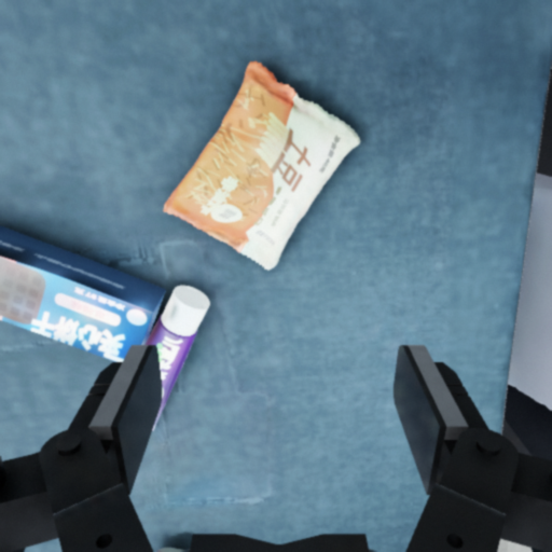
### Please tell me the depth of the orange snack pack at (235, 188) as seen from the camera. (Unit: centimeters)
It's roughly 35.4 cm from the lens.

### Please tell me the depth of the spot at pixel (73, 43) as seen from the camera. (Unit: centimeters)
It's roughly 34.1 cm from the lens.

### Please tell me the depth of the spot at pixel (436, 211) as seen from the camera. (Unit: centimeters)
It's roughly 39.1 cm from the lens.

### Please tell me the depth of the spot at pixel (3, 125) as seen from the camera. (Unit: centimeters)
It's roughly 36.0 cm from the lens.

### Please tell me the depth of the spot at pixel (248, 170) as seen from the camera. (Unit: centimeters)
It's roughly 35.1 cm from the lens.

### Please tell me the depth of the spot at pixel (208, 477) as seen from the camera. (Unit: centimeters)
It's roughly 48.6 cm from the lens.

